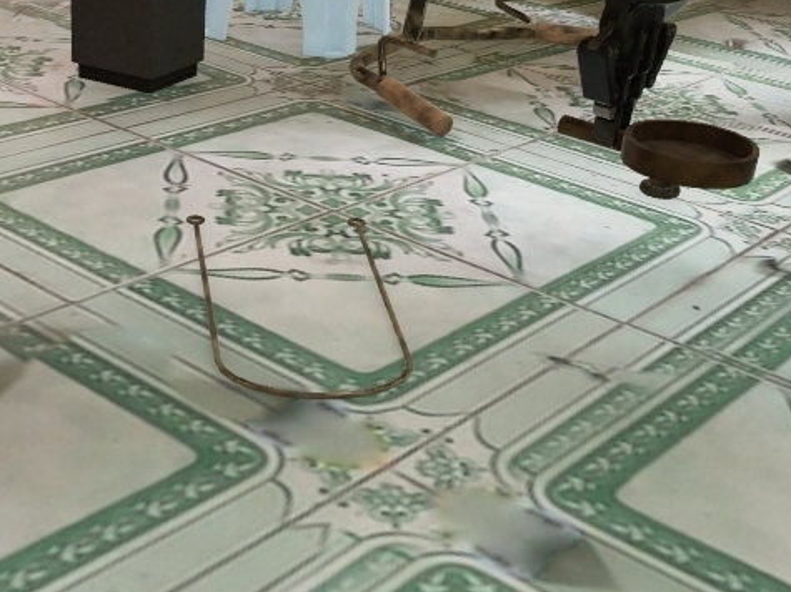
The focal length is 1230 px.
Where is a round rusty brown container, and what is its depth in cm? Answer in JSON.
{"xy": [680, 145], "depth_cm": 107.1}
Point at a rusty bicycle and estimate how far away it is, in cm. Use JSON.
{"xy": [435, 118], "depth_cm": 133.4}
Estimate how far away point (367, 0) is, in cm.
180.4
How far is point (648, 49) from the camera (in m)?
1.021
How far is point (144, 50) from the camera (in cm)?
140.2
